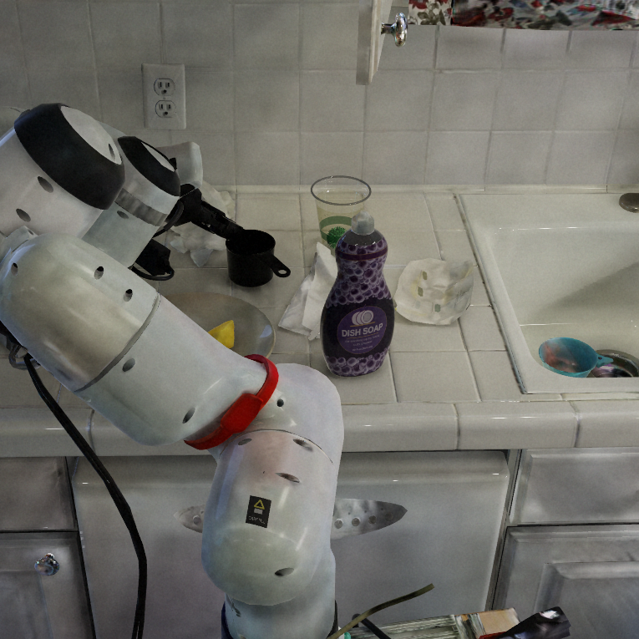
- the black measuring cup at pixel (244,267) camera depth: 1.52 m
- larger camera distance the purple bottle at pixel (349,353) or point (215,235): Point (215,235)
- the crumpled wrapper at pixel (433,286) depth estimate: 1.56 m
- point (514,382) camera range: 1.37 m
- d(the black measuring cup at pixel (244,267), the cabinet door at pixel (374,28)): 0.62 m
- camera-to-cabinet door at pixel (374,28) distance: 0.95 m
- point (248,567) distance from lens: 0.81 m
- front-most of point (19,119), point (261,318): Point (19,119)
